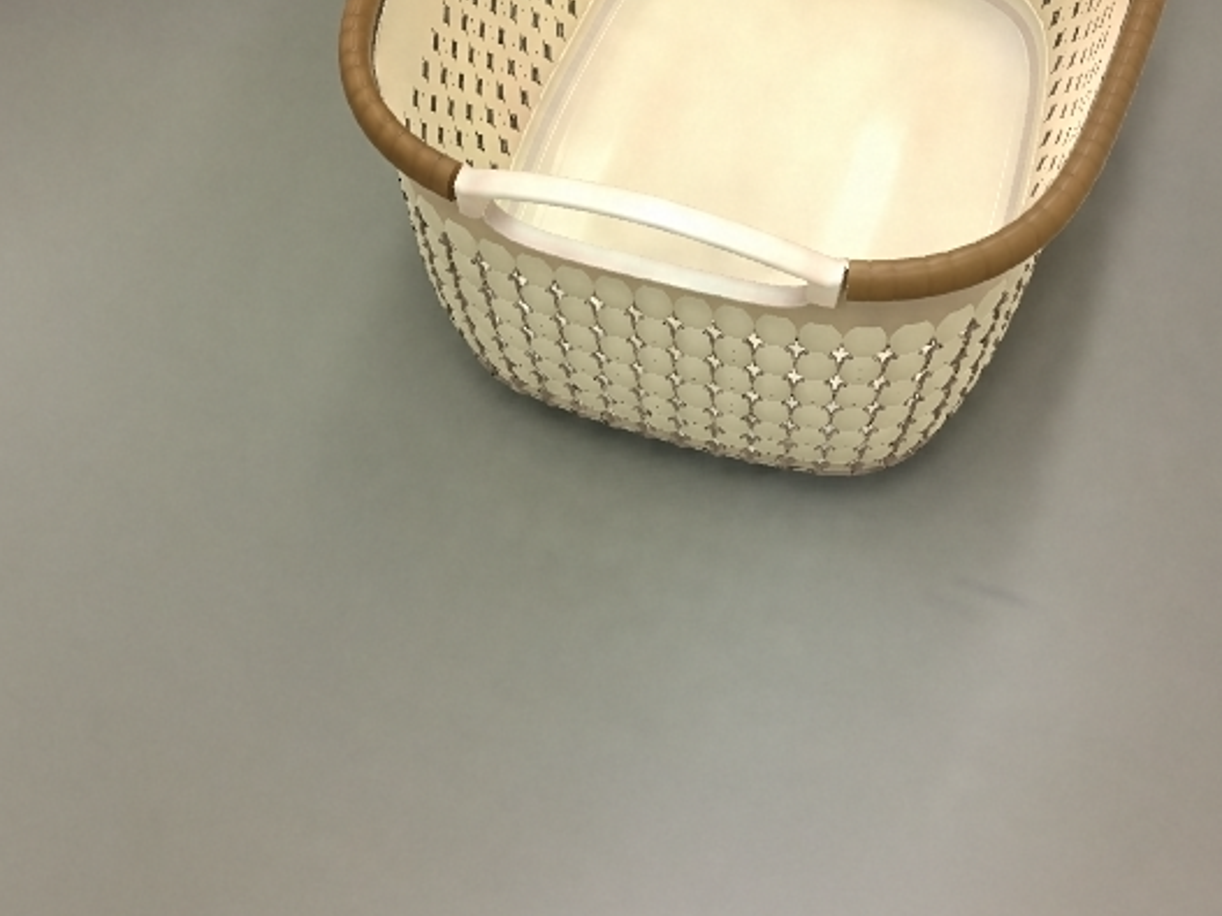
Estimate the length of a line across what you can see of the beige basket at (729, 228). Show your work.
Real span ≈ 20.8 cm
Opposite edges: (376, 148), (1113, 148)
Span in the image = 1113 − 376 = 737 px
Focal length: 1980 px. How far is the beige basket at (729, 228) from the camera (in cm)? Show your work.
Depth = focal length × real span ÷ span in the image = 1980 × 20.8 ÷ 737 = 55.9 cm
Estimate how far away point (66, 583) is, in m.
0.69
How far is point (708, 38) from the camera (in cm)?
78.0
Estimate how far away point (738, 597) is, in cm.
66.7
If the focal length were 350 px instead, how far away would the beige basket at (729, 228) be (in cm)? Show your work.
Depth = focal length × real span ÷ span in the image = 350 × 20.8 ÷ 737 = 9.9 cm
